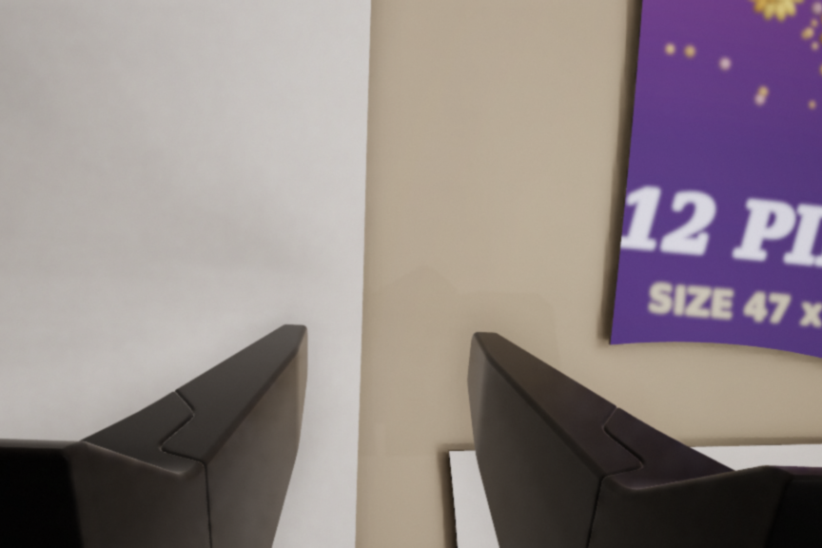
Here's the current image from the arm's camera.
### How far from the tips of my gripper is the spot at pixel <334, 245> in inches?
Approx. 1.2 inches

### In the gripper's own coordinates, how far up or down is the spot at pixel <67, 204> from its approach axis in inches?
0.9 inches up

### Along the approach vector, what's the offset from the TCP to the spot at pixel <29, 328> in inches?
Approx. 0.5 inches

